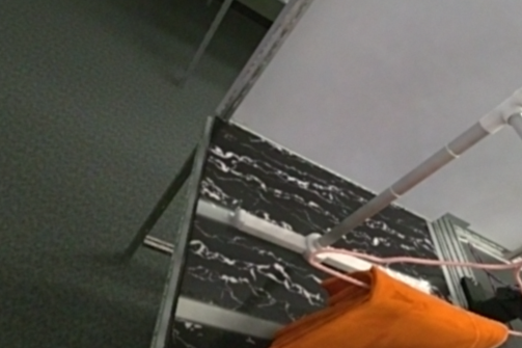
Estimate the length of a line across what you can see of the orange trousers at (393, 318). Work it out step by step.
Physical span ≈ 26.5 cm
Opposite edges: (273, 335), (464, 309)
Apparent span = √((464 − 273)² + (335 − 309)²) = 193 px
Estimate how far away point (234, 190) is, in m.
0.834
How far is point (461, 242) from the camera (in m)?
1.200
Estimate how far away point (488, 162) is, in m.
1.038
